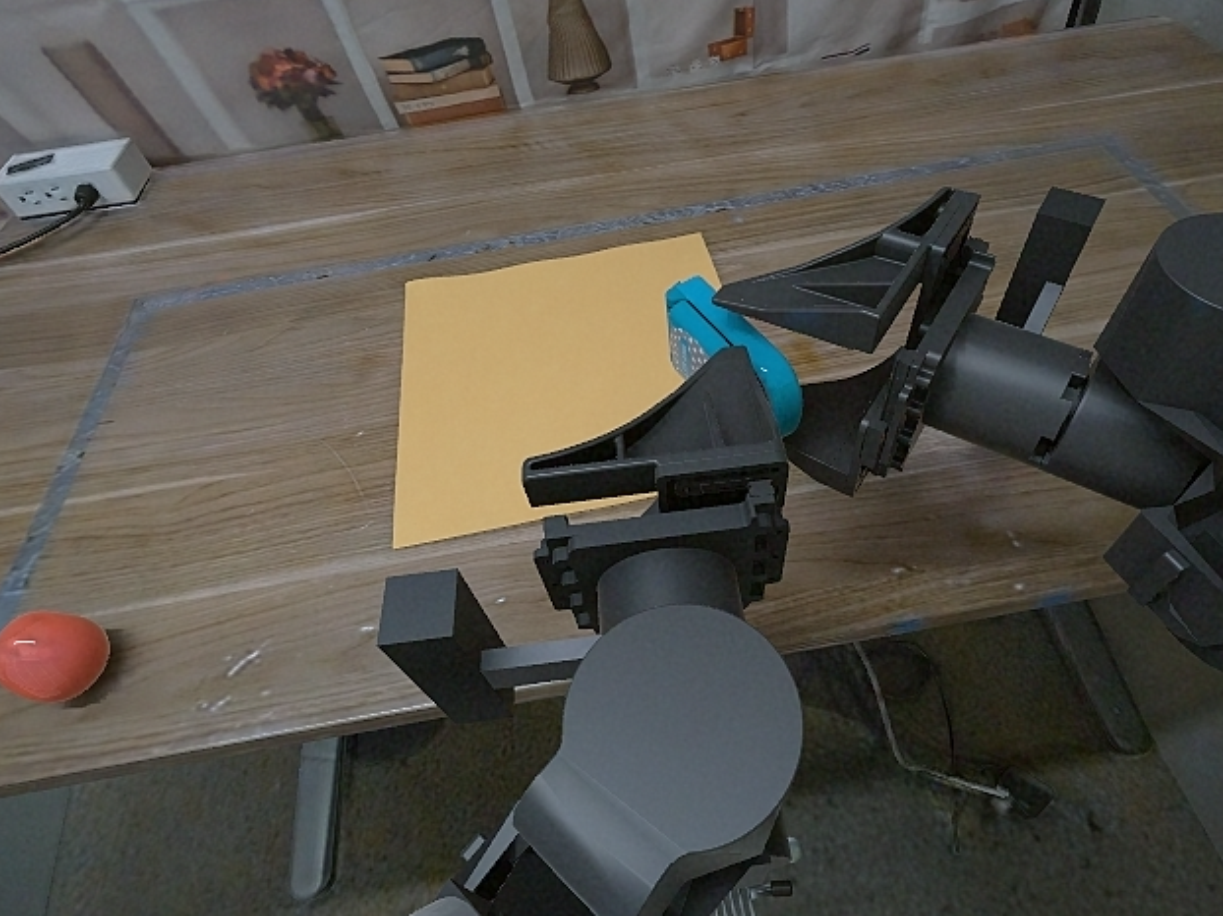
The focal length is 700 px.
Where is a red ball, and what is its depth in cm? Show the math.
Location: (71, 649)
Edge pixels: (49, 611), (49, 701)
Size in the image = 701 - 611 = 90 px
True size ≈ 5.6 cm
Distance = focal length × true size / size in the image = 700 × 5.6 / 90 = 43.6 cm
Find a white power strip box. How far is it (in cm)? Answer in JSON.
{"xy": [65, 189], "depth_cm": 80.4}
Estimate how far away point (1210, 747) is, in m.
1.071
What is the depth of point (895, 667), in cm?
128.2
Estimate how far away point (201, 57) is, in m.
0.777
